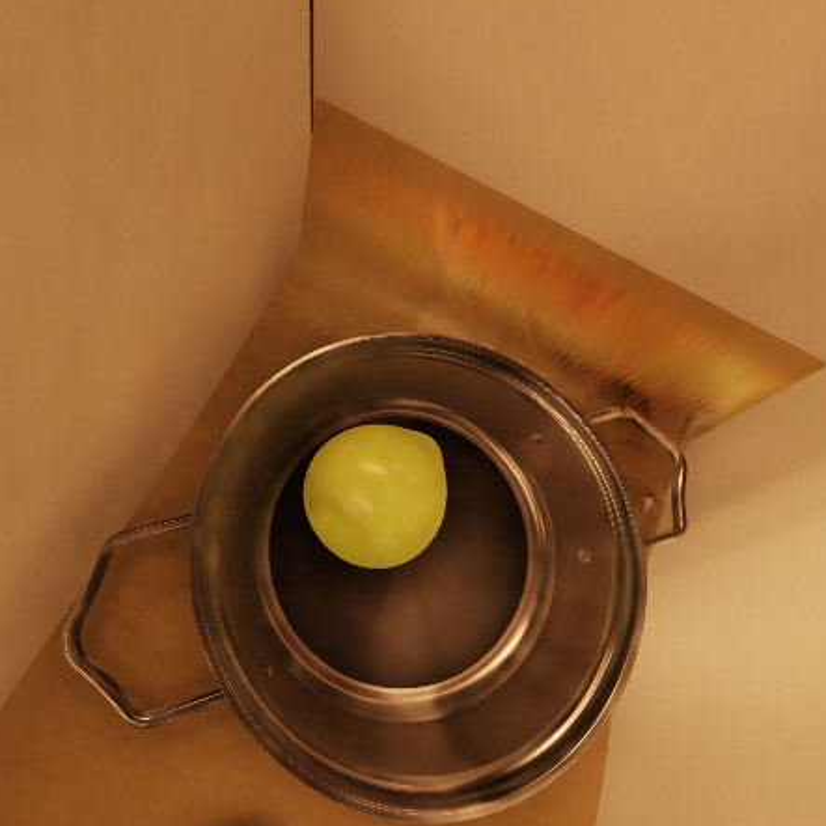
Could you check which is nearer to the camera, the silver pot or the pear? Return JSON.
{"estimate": "pear"}
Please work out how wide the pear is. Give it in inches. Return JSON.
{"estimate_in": 1.2}
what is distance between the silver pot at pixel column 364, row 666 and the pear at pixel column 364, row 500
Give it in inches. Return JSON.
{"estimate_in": 2.0}
